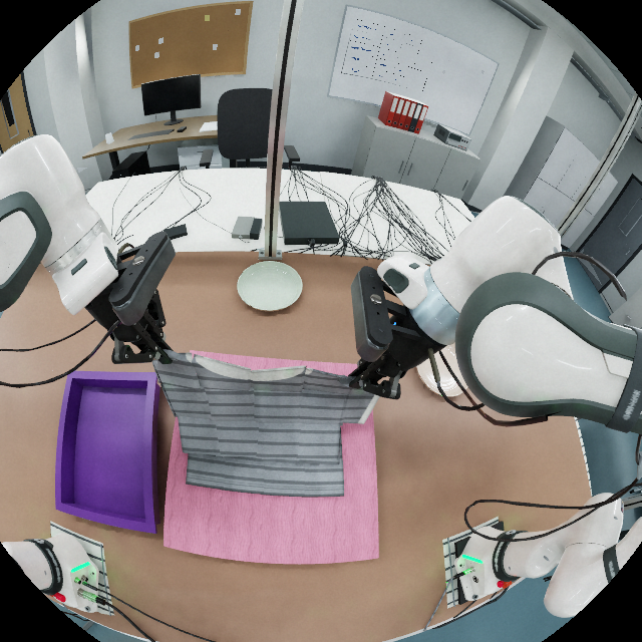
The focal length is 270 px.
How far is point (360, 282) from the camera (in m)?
0.315
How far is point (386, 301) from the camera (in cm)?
30.0
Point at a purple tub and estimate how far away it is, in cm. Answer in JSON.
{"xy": [120, 446], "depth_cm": 47.4}
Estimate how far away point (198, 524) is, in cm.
36.9
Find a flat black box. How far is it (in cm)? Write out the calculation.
Position in the image: (322, 227)
Edge pixels: (280, 222), (334, 222)
Apparent size = 334 − 280 = 54 px
Actual size ≈ 20.9 cm
Distance = focal length × actual size / apparent size = 270 × 20.9 / 54 = 104.5 cm
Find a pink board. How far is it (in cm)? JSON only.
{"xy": [313, 526], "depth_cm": 40.7}
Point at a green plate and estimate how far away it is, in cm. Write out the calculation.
Position in the image: (281, 289)
Edge pixels: (236, 285), (301, 285)
Apparent size = 301 − 236 = 65 px
Actual size ≈ 20.1 cm
Distance = focal length × actual size / apparent size = 270 × 20.1 / 65 = 83.5 cm
